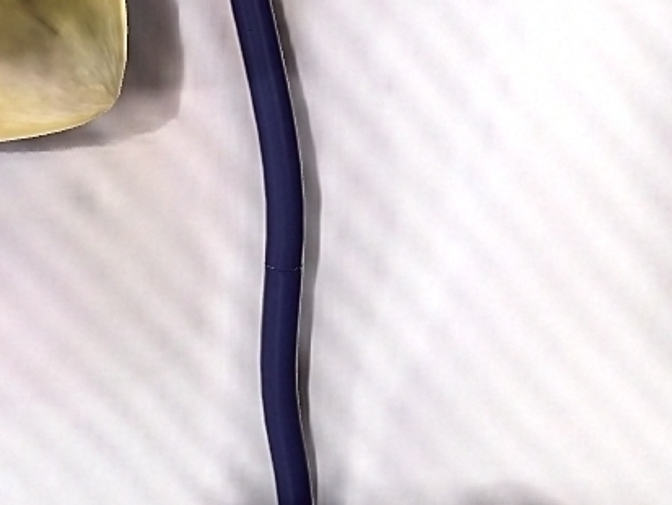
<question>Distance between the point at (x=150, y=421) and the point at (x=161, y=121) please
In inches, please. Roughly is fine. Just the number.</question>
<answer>2</answer>
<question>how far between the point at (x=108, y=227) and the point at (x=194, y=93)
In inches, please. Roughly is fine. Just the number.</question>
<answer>1</answer>
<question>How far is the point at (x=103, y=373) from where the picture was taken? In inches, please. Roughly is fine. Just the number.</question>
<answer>12</answer>
